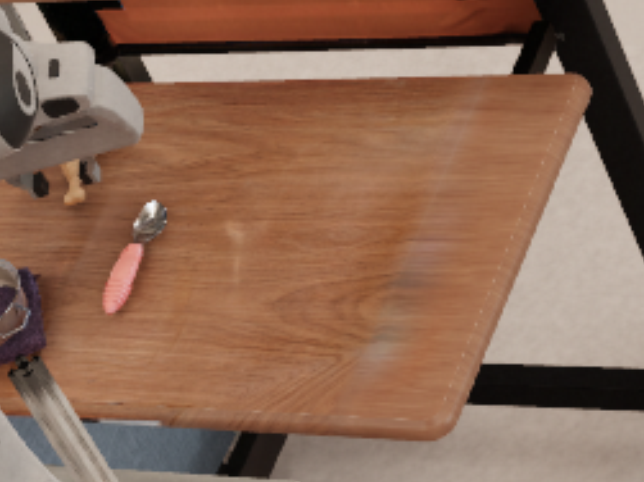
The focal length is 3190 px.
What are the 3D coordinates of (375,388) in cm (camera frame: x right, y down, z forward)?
(4.4, 12.1, 262.7)

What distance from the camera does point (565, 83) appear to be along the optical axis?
9.210 feet

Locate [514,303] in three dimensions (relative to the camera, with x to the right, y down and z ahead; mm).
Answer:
(214, 70, 3564)

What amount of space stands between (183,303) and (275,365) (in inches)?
5.39

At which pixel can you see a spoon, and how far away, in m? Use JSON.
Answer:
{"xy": [114, 293], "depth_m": 2.807}

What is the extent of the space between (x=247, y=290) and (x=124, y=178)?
9.08 inches

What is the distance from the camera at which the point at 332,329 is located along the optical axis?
2.69 metres

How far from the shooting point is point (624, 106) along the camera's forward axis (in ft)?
9.71

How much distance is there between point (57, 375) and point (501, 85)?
469 mm

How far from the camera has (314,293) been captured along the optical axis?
2734mm

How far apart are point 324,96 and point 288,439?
0.72 m

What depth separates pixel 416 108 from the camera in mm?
2856

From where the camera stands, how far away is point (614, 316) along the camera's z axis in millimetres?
3494

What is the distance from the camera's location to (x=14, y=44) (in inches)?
106.83

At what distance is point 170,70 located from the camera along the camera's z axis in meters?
4.09
